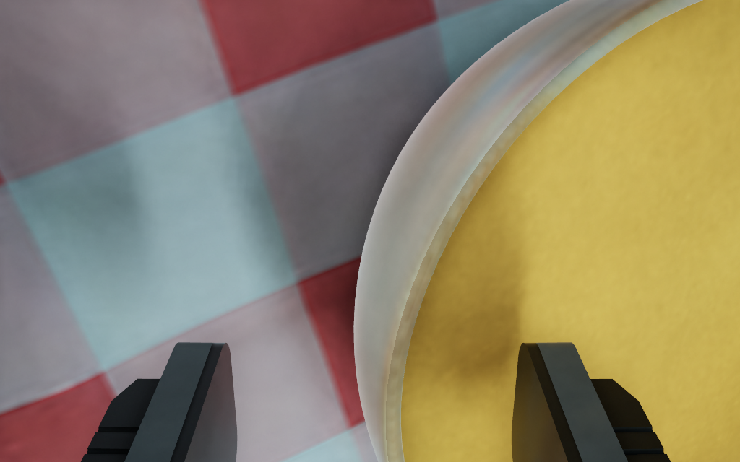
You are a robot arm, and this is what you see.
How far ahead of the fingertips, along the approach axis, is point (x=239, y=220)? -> 4.5 cm
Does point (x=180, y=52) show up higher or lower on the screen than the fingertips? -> Higher
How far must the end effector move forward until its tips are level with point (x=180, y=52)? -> 4.0 cm
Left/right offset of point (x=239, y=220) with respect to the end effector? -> Left 2.5 cm
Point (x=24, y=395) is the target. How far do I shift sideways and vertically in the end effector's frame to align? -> Left 6.4 cm and down 1.7 cm
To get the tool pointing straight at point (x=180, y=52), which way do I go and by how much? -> Left 3.2 cm and up 4.3 cm
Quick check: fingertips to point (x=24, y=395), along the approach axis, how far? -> 2.9 cm
